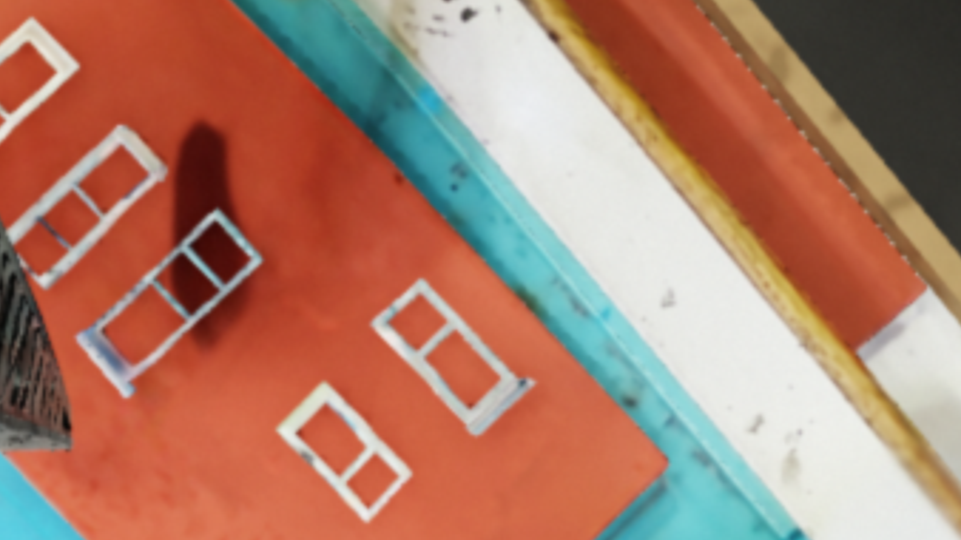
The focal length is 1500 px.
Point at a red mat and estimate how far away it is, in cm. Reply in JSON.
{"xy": [135, 487], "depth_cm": 32.0}
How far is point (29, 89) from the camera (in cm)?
31.7
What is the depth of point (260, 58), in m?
0.320
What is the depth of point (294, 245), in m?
0.321
